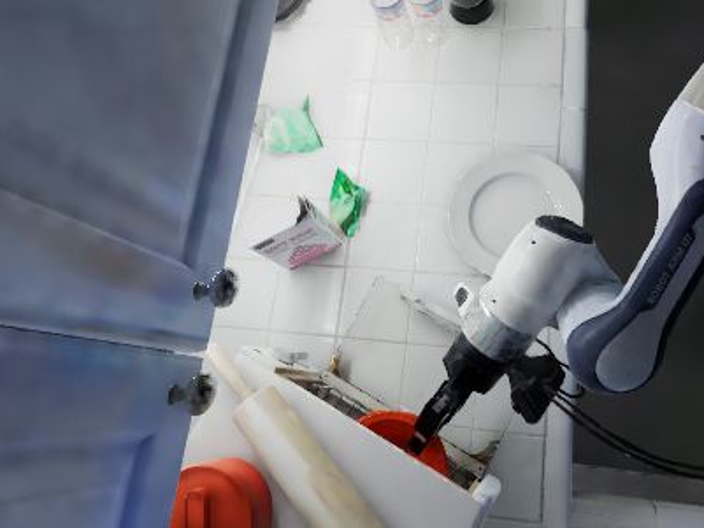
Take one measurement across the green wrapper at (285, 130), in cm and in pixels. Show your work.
Physical span ≈ 8.4 cm
Opposite edges: (265, 137), (312, 123)
Span in pixels = √((312 - 265)² + (137 - 123)²) = 49 px
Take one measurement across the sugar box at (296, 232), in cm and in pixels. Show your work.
Physical span ≈ 11.8 cm
Opposite edges: (257, 252), (327, 217)
Span in pixels = √((327 - 257)² + (252 - 217)²) = 78 px
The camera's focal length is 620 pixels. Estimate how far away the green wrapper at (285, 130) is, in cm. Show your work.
Depth = focal length × physical span / span in pixels = 620 × 8.4 / 49 = 106.3 cm
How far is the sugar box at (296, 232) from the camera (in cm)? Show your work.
Depth = focal length × physical span / span in pixels = 620 × 11.8 / 78 = 93.8 cm
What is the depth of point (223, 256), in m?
0.51
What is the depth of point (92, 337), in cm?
38.5
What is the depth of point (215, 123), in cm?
49.3
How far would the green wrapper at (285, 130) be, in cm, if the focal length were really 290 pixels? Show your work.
Depth = focal length × physical span / span in pixels = 290 × 8.4 / 49 = 49.7 cm
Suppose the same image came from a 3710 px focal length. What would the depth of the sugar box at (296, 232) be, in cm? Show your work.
Depth = focal length × physical span / span in pixels = 3710 × 11.8 / 78 = 561.3 cm
